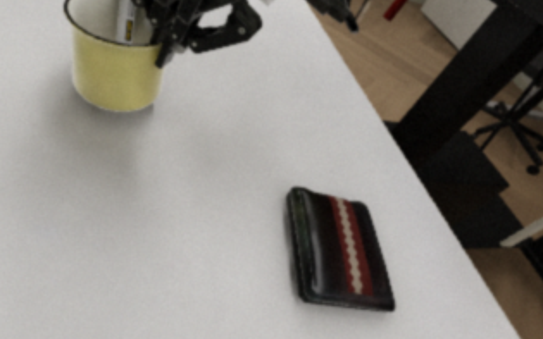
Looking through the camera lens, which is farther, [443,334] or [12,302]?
[443,334]

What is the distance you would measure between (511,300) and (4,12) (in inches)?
68.07

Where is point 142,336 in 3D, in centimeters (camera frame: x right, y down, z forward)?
(-8.8, 10.9, 23.6)

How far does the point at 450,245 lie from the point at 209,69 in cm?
35.9

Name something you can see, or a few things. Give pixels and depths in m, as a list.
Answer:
- striped wallet (342,262): 0.299 m

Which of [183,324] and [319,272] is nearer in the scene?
[183,324]

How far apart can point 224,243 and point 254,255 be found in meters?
0.027

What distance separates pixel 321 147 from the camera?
1.413 ft

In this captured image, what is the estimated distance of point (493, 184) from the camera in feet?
3.305

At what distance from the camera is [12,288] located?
0.223 meters

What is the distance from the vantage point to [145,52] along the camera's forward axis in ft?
0.931

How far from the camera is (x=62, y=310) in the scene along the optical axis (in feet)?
0.745

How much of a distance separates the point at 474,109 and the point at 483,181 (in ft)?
1.710

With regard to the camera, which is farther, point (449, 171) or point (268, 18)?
point (449, 171)

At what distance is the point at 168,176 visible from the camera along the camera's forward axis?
321mm

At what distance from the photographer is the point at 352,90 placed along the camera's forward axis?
54.9cm

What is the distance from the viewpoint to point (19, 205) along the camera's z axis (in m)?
0.255

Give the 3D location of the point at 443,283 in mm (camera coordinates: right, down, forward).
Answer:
(168, 108, 365)
